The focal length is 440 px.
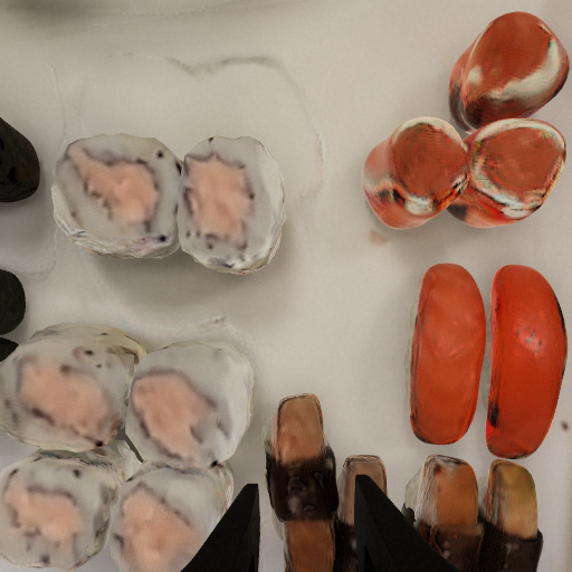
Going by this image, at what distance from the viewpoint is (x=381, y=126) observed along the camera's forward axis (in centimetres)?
18.0

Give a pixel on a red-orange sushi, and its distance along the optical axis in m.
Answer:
[518, 58], 0.147 m

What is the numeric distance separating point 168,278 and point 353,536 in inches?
4.64

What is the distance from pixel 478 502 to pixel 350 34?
191 millimetres

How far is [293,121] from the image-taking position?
18.1 centimetres

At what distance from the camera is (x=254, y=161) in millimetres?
141

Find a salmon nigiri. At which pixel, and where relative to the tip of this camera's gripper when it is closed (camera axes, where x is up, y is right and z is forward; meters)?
(447, 396), offset (0.015, 0.050, 0.043)

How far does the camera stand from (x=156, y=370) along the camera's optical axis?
0.461ft

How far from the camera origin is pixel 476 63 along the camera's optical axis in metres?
0.15

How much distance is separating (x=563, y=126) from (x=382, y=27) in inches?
3.34

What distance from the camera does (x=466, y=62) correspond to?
0.16 m

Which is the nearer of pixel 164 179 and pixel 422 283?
pixel 164 179

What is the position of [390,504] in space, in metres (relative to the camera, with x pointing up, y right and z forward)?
(-0.043, 0.021, 0.087)

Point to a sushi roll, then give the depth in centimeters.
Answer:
(172, 417), 14.1 centimeters

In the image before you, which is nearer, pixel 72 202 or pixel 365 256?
pixel 72 202

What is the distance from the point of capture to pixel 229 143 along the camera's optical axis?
14.1cm

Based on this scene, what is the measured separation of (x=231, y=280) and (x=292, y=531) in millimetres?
94

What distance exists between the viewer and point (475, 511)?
152 mm

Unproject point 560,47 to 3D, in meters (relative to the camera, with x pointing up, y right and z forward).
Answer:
(0.079, 0.090, 0.144)

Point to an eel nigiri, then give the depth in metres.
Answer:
(296, 460), 0.150 metres

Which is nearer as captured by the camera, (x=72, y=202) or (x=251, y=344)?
(x=72, y=202)
